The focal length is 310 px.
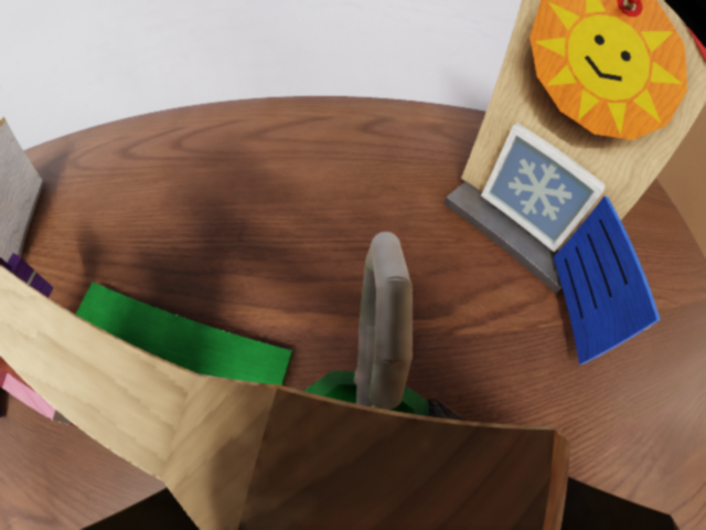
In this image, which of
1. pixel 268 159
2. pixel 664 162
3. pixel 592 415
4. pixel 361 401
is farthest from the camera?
pixel 268 159

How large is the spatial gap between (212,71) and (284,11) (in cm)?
13.7

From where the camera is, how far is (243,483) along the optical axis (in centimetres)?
1.4

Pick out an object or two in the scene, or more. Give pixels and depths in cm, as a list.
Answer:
- sun [606,72]: 12.4 cm

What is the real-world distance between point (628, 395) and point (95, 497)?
0.451m

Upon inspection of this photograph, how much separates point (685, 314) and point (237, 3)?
2.344 ft

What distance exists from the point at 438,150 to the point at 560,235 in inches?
6.99

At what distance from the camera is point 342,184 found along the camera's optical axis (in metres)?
0.299

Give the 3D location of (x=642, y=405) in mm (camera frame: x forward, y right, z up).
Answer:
(178, 275, -134)

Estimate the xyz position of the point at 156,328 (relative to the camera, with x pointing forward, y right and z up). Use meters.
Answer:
(0.194, -0.146, -0.047)

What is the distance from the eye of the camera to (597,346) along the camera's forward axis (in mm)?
173

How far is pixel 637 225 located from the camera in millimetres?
313

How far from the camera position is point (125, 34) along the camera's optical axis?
0.878ft

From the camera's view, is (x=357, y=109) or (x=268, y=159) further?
(x=357, y=109)

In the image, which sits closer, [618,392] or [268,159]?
[618,392]

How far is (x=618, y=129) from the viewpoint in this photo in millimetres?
140

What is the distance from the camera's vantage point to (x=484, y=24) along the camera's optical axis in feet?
0.995

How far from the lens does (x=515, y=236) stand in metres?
0.263
